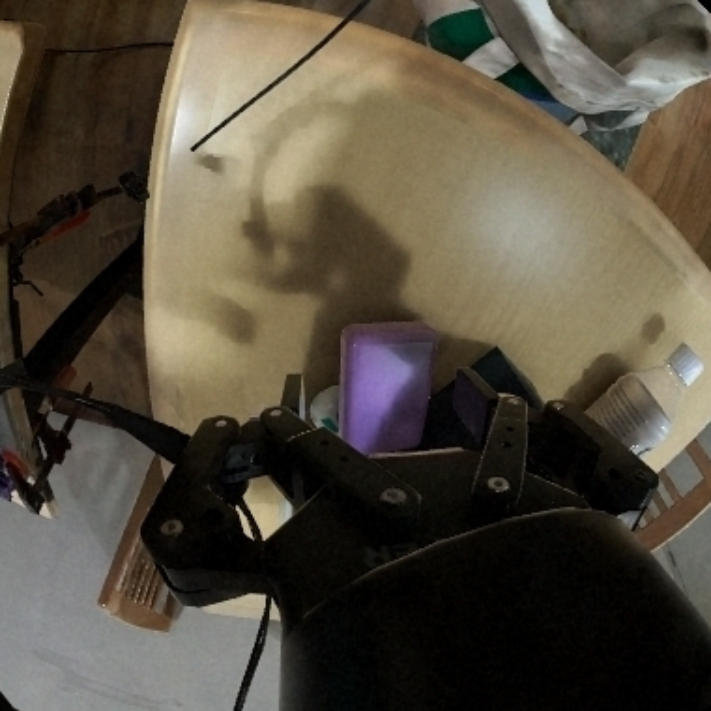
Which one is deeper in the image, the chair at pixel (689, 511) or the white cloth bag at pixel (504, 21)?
the chair
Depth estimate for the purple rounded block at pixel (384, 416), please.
~18.6 cm
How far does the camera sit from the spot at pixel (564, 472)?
~11.2 cm
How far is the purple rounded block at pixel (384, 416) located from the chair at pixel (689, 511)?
~81.9 cm
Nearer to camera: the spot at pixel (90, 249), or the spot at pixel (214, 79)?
the spot at pixel (214, 79)
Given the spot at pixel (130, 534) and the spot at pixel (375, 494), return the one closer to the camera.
the spot at pixel (375, 494)
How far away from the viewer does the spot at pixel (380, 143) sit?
~12.7 cm
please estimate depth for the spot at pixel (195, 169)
~12.5 cm
